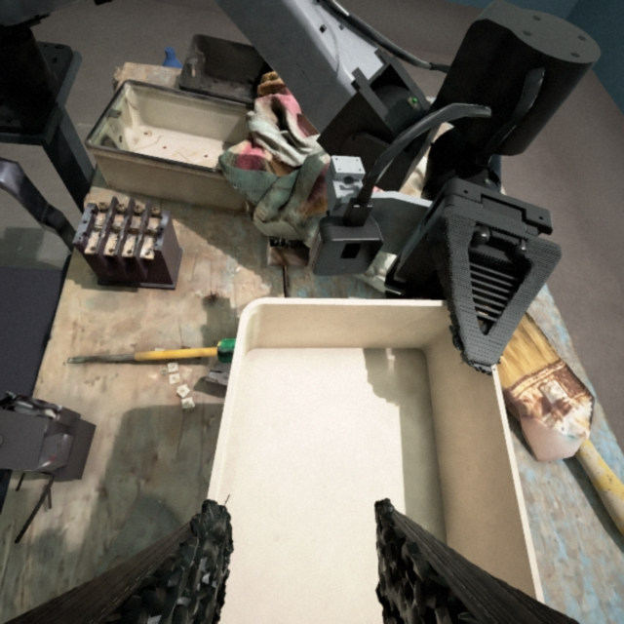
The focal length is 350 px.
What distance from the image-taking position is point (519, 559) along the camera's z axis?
136 millimetres

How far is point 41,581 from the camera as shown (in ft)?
0.858

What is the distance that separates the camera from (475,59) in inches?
8.19

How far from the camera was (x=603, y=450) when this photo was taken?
1.264ft

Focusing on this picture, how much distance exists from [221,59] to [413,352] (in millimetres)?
558

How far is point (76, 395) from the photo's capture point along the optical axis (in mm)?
324

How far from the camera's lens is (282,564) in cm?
16.2

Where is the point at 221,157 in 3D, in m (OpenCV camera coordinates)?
(-0.100, -0.171, 0.384)

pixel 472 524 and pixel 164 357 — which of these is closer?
pixel 472 524

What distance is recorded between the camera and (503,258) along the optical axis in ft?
0.608

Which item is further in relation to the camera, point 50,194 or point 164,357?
point 50,194

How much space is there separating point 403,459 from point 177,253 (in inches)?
12.76

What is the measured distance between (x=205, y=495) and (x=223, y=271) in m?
0.235

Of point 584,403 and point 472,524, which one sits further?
point 584,403

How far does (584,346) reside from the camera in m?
1.307

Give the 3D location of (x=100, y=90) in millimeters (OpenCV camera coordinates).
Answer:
(-925, -972, 1521)

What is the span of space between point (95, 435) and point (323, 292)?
0.271 m
